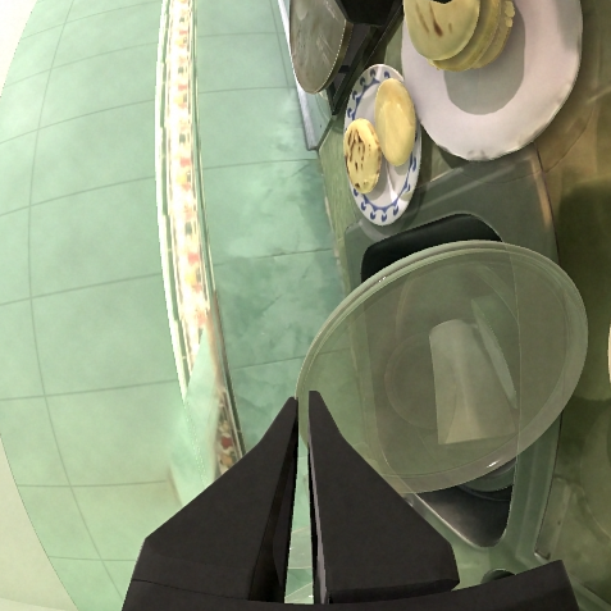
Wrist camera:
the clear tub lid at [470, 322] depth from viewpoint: 10.0 cm
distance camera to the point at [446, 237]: 45.9 cm
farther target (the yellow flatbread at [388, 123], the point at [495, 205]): the yellow flatbread at [388, 123]
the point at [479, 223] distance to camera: 34.4 cm
